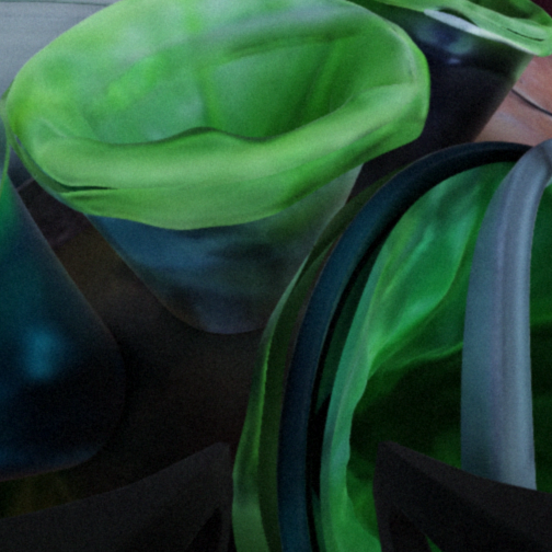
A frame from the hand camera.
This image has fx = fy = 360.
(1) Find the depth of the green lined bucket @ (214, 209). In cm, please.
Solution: 13.6 cm.
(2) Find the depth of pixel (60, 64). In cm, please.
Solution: 19.4 cm.
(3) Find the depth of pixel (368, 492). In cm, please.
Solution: 27.2 cm.
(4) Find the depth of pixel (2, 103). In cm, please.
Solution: 16.6 cm.
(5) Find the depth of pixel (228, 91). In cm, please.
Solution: 32.9 cm.
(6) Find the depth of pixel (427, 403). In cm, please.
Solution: 32.6 cm.
